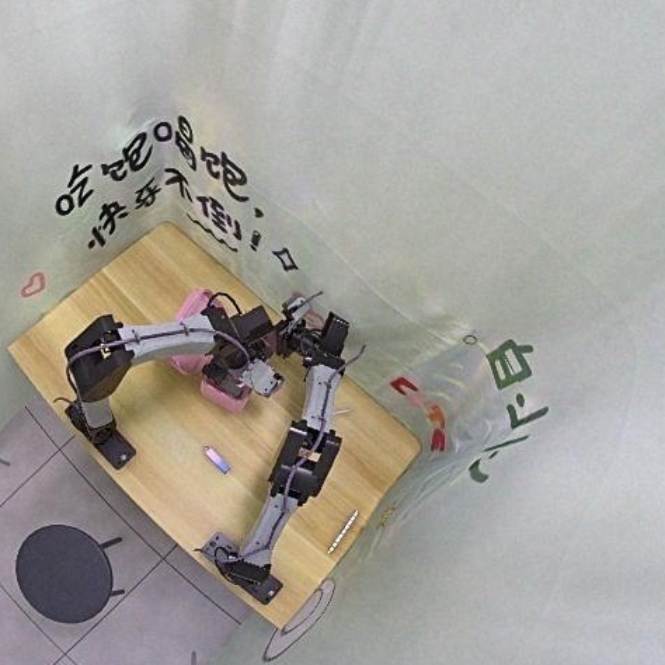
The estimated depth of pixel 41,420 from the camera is 156.0 cm.
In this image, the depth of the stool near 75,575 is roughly 102.6 cm.
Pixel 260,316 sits 86.2 cm from the camera.
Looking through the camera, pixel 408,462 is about 116.6 cm away.
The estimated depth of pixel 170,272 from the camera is 119.8 cm.
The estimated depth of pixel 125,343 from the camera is 62.6 cm.
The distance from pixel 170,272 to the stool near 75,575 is 94.2 cm.
